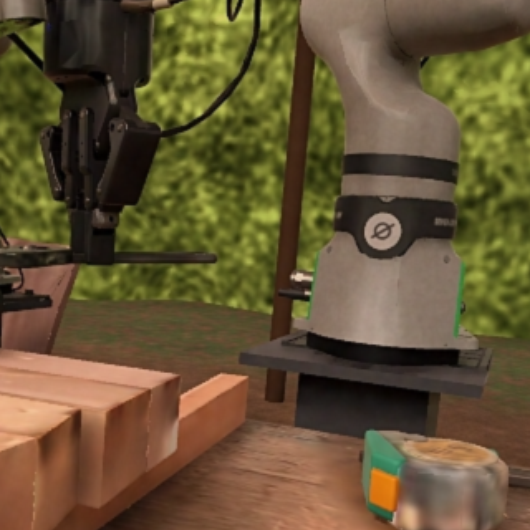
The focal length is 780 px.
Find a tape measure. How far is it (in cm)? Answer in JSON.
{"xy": [471, 505], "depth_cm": 34.3}
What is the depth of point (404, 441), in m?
0.388
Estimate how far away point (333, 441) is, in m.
0.499
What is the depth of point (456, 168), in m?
0.749
